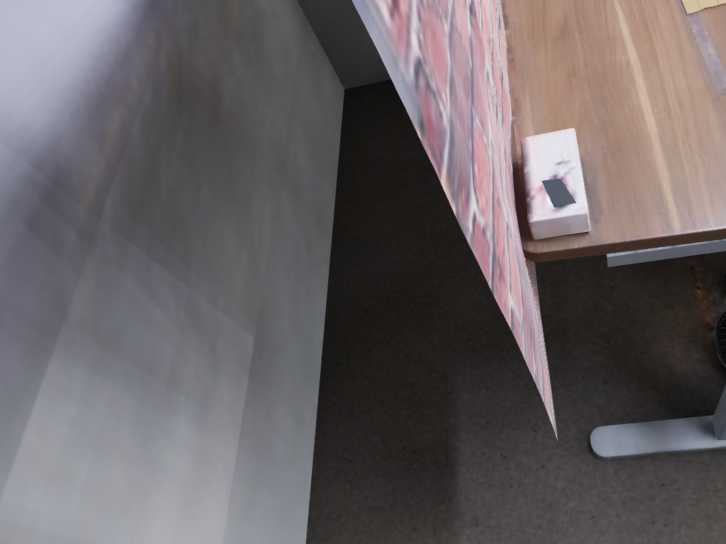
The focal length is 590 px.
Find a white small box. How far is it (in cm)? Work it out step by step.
Position in the image: (560, 185)
Opposite edges: (524, 188), (583, 179)
Span in the image = sqrt((583 - 524)^2 + (188 - 179)^2) = 60 px
Physical span ≈ 7.2 cm
Distance from the camera = focal length * physical span / span in the image = 590 * 7.2 / 60 = 70.8 cm
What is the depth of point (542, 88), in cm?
89.7
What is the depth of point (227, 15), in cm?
160.9
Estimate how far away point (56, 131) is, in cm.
98.2
